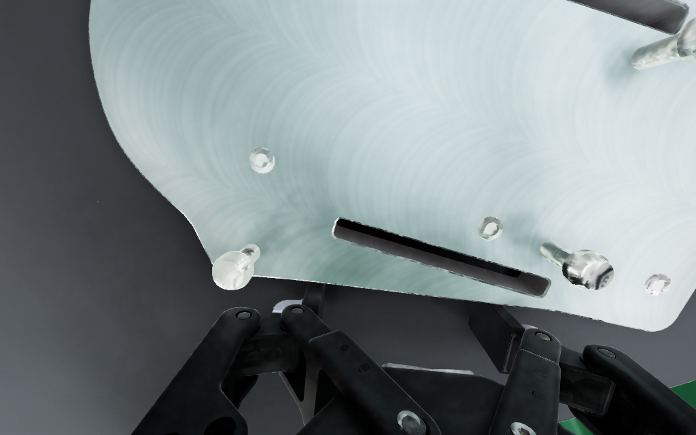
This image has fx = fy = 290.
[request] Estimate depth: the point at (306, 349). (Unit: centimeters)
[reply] 9.1 cm
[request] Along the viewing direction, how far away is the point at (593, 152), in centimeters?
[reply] 11.7 cm
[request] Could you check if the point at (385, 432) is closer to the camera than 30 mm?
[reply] nope
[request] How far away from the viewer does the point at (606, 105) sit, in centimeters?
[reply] 11.3 cm
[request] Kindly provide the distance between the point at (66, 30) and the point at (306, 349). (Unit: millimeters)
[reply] 177 mm
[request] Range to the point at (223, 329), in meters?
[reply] 0.095 m
